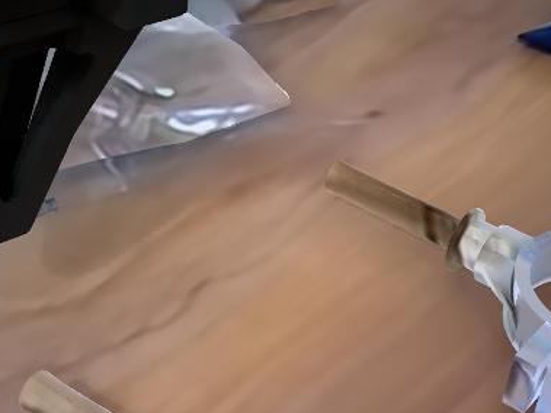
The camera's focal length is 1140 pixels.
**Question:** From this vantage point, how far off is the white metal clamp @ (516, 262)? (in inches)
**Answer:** The camera is 14in from the white metal clamp @ (516, 262).

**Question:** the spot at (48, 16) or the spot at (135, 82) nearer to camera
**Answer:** It looks like the spot at (48, 16) is nearer.

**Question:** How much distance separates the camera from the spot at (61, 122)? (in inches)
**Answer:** Estimated at 11in.

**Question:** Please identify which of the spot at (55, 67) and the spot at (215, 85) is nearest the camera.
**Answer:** The spot at (55, 67), it seems.

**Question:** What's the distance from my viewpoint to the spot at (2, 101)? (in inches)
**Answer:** 12in from the camera.

